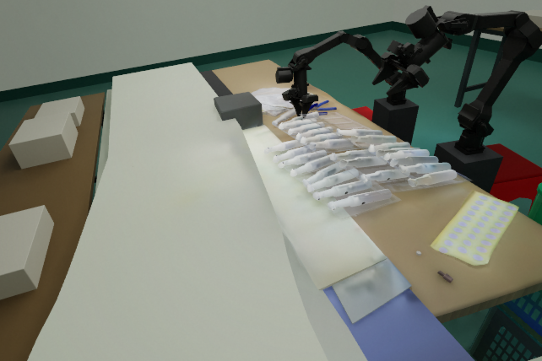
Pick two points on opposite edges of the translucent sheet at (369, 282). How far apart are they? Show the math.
Physical size ≈ 8.7 cm
Edge pixels: (362, 270), (382, 305)
Apparent size = √((382 − 362)² + (305 − 270)²) = 40 px
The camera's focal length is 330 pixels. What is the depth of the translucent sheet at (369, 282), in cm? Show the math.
Depth = focal length × physical size / apparent size = 330 × 8.7 / 40 = 71.8 cm
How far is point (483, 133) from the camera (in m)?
1.063
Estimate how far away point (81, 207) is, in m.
1.097
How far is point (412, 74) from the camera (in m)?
0.899
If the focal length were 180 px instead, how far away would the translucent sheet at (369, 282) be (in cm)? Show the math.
Depth = focal length × physical size / apparent size = 180 × 8.7 / 40 = 39.1 cm
